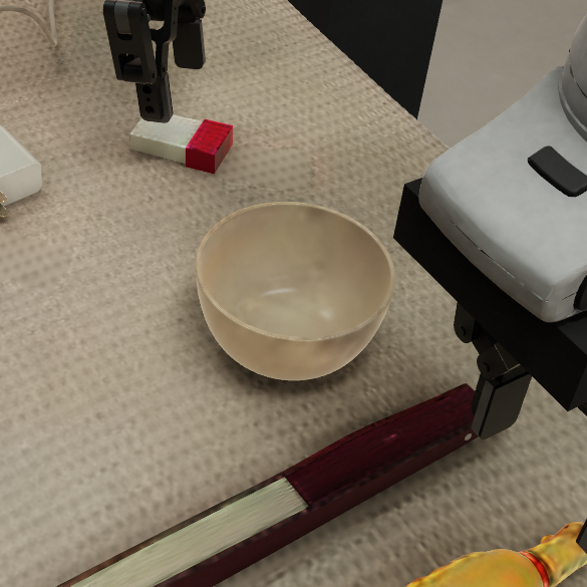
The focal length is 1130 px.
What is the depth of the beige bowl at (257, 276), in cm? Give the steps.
True span ≈ 11.3 cm
Edges: (197, 290), (394, 290)
Span in pixels = 394 − 197 = 197 px
Depth = focal length × true span ÷ span in pixels = 1130 × 11.3 ÷ 197 = 64.8 cm
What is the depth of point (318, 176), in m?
0.822
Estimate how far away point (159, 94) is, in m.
0.764
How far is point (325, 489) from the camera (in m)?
0.604
